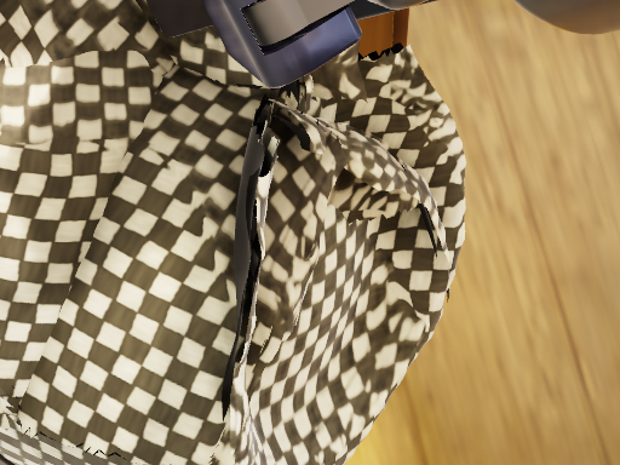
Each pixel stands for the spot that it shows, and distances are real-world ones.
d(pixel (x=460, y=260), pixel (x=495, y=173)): 0.09 m
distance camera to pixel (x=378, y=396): 0.66 m
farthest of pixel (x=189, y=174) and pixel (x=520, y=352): pixel (x=520, y=352)
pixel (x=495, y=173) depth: 1.93 m
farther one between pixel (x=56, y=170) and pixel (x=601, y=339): pixel (x=601, y=339)
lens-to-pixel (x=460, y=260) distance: 1.89 m
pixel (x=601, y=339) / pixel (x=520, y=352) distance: 0.07 m
